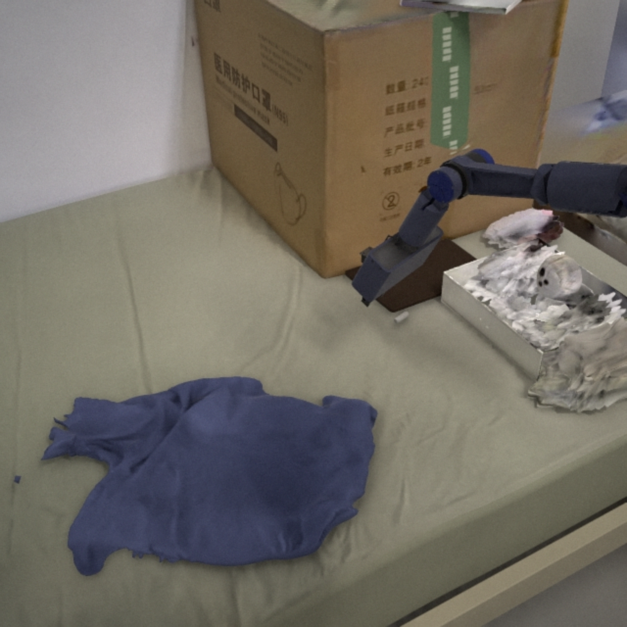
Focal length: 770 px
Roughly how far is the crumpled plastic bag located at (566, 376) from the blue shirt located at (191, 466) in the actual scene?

roughly 60 centimetres

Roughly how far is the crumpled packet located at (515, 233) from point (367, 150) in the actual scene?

roughly 39 centimetres

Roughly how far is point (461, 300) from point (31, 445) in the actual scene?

roughly 79 centimetres

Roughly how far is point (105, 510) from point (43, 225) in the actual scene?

roughly 86 centimetres

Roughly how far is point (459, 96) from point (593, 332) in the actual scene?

roughly 52 centimetres

